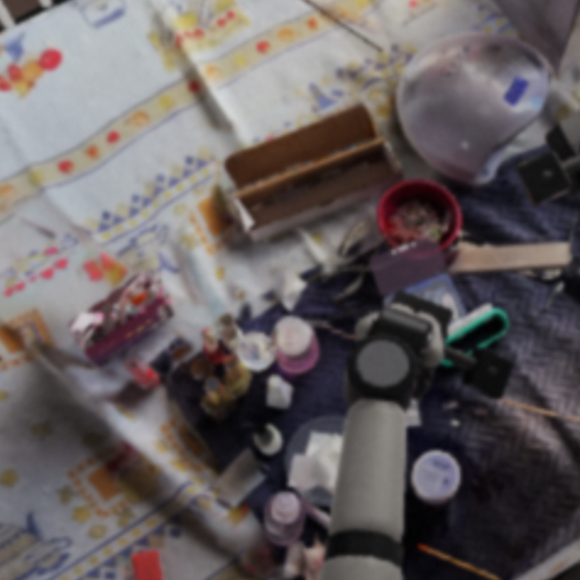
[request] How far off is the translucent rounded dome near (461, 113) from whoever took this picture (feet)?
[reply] About 4.3 ft.
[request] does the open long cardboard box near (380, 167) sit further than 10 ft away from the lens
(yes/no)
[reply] No.
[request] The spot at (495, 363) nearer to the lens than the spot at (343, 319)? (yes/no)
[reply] Yes.
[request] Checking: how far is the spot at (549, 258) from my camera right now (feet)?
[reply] About 4.4 ft.
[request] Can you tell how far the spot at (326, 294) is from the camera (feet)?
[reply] About 4.5 ft.
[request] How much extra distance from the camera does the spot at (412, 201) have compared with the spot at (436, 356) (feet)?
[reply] About 1.0 ft.
